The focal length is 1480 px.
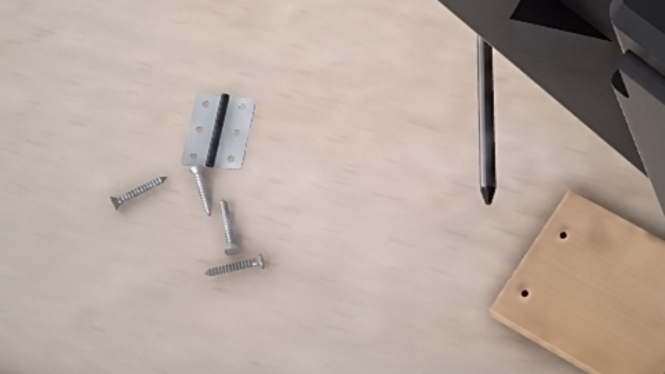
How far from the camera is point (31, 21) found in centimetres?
76.1

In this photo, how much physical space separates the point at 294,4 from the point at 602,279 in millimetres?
213

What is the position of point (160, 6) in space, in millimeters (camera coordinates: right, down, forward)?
(-87, -91, 752)

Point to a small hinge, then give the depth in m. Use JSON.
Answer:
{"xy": [211, 155], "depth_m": 0.705}

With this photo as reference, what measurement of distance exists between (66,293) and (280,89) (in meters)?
0.140

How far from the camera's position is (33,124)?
0.734 m

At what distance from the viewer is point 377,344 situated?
65.5 centimetres

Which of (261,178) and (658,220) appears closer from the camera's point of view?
(658,220)

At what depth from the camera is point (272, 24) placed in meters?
0.736

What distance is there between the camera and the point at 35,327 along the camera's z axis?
0.686 metres

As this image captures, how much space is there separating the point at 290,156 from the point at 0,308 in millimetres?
151

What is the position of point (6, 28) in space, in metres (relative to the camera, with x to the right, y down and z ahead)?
(-0.166, -0.081, 0.762)

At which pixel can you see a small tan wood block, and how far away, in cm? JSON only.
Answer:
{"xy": [609, 275], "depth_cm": 64.2}

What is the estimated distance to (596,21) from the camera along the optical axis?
0.309 meters

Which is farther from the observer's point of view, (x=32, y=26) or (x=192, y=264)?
(x=32, y=26)

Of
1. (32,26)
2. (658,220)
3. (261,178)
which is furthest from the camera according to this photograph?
(32,26)

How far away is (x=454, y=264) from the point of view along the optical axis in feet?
2.181

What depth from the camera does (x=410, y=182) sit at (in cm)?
68.6

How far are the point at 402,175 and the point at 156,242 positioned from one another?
11.8 centimetres
